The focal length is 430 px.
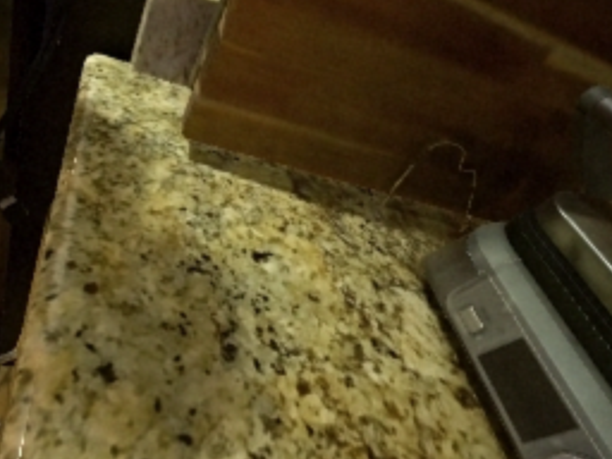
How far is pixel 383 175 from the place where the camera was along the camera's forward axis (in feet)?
1.544

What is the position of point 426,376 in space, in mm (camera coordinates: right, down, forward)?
(87, 115, 366)

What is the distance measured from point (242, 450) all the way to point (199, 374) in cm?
4.9

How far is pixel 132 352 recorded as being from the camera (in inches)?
9.43

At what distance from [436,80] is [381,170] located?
0.103 meters

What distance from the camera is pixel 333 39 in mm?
338

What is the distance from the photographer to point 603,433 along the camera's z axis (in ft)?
1.017

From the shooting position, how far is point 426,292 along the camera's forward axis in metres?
0.443

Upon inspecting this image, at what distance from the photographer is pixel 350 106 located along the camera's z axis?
1.284ft

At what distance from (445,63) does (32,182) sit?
0.543m

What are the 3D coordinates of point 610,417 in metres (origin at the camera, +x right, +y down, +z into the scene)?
(0.180, 0.115, 0.315)

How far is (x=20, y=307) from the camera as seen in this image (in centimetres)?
76.2

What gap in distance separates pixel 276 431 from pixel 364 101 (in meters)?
0.276

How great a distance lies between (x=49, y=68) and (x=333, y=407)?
464 mm

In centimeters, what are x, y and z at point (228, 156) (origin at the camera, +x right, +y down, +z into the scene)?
(-8.3, -7.4, 42.2)

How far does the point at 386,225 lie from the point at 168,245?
0.259 m

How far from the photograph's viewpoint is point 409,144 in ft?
1.462

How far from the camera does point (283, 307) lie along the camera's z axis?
33.0cm
